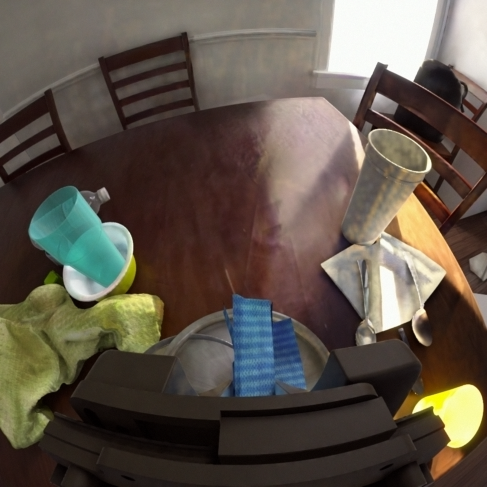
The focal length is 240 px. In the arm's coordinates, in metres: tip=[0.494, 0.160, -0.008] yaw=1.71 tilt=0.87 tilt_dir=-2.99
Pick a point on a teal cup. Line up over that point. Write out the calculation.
Teal cup: pixel (94, 255)
Going straight down, the gripper lands at: (251, 383)
Gap right in the image: about -0.201 m
Gap up in the image: about 0.144 m
Image right, in the arm's axes = (cos(yaw), sin(yaw)) = (cos(1.71), sin(1.71)) = (-0.139, 0.990)
Image up, in the arm's axes = (-sin(yaw), cos(yaw)) = (-0.990, -0.139)
Move = gap right * image right + gap up * image up = -0.201 * (-0.139, 0.990) + 0.144 * (-0.990, -0.139) = (-0.115, -0.219) m
New position = tip + move = (0.494, 0.160) + (-0.115, -0.219) = (0.379, -0.059) m
Distance to move = sqrt((-0.115)^2 + (-0.219)^2) = 0.247 m
Lined up already (within 0.02 m)? 0.247 >= 0.02, so no
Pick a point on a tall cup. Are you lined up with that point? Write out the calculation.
Tall cup: pixel (392, 167)
Going straight down, the gripper lands at: (251, 383)
Gap right in the image: about 0.169 m
Gap up in the image: about 0.193 m
Image right, in the arm's axes = (cos(yaw), sin(yaw)) = (cos(1.71), sin(1.71)) = (-0.139, 0.990)
Image up, in the arm's axes = (-sin(yaw), cos(yaw)) = (-0.990, -0.139)
Move = gap right * image right + gap up * image up = 0.169 * (-0.139, 0.990) + 0.193 * (-0.990, -0.139) = (-0.215, 0.140) m
New position = tip + move = (0.494, 0.160) + (-0.215, 0.140) = (0.279, 0.300) m
Distance to move = sqrt((-0.215)^2 + 0.140^2) = 0.257 m
Lined up (within 0.02 m)? 0.257 >= 0.02, so no
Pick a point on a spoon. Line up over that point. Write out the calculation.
Spoon: pixel (363, 329)
Going straight down, the gripper lands at: (251, 383)
Gap right in the image: about 0.160 m
Gap up in the image: about 0.056 m
Image right, in the arm's axes = (cos(yaw), sin(yaw)) = (cos(1.71), sin(1.71)) = (-0.139, 0.990)
Image up, in the arm's axes = (-sin(yaw), cos(yaw)) = (-0.990, -0.139)
Move = gap right * image right + gap up * image up = 0.160 * (-0.139, 0.990) + 0.056 * (-0.990, -0.139) = (-0.078, 0.151) m
New position = tip + move = (0.494, 0.160) + (-0.078, 0.151) = (0.416, 0.311) m
Distance to move = sqrt((-0.078)^2 + 0.151^2) = 0.170 m
Lined up already (within 0.02 m)? 0.170 >= 0.02, so no
